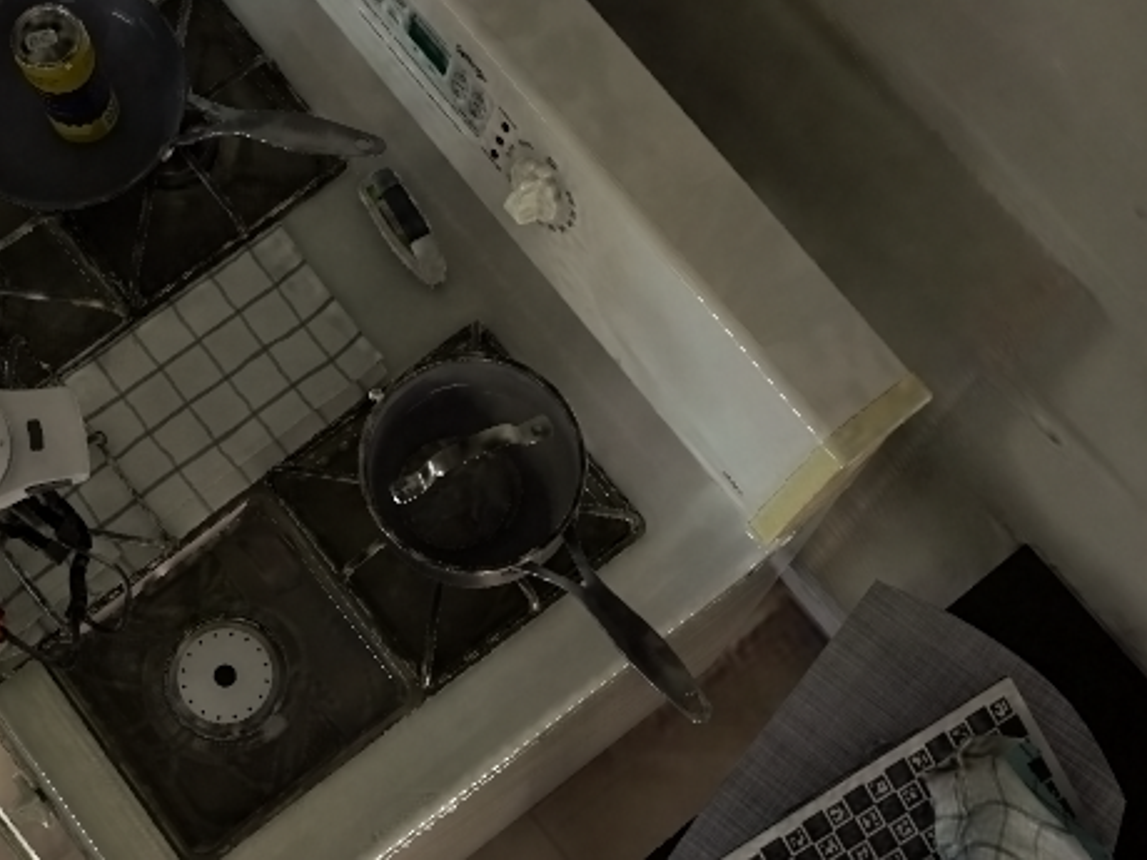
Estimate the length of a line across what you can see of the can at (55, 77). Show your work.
Actual size ≈ 5.6 cm
Endpoints: (32, 89), (97, 57)
Apparent size = √((97 − 32)² + (89 − 57)²) = 72 px
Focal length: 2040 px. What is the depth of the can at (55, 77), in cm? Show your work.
Distance = focal length × actual size / apparent size = 2040 × 5.6 / 72 = 158.7 cm
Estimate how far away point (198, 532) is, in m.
1.61
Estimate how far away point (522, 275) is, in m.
1.66
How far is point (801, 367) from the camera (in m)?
1.35
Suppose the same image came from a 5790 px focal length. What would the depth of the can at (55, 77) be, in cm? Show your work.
Distance = focal length × actual size / apparent size = 5790 × 5.6 / 72 = 450.3 cm
